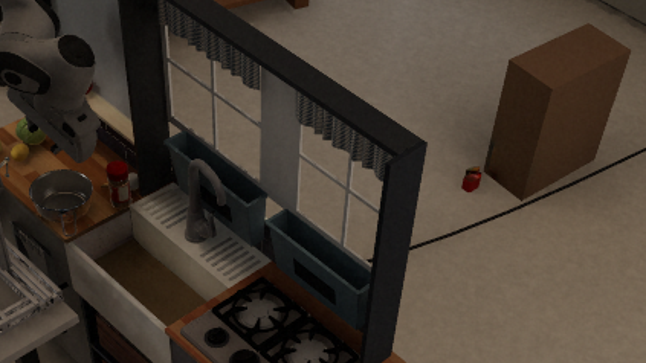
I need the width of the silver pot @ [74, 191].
0.4ft
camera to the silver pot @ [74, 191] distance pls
6.9ft
